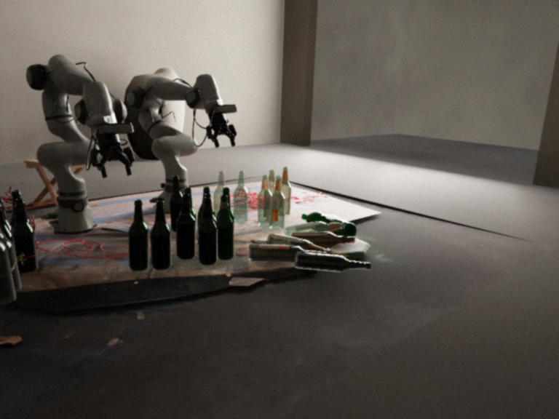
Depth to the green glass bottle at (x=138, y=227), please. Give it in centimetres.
Maybe 163 centimetres.
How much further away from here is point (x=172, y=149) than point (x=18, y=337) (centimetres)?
Something like 104 centimetres.
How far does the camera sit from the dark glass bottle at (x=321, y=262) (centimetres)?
170 centimetres.
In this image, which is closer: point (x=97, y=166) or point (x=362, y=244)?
Point (x=97, y=166) is closer to the camera.
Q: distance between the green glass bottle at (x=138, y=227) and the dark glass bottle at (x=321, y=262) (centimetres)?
~67 centimetres
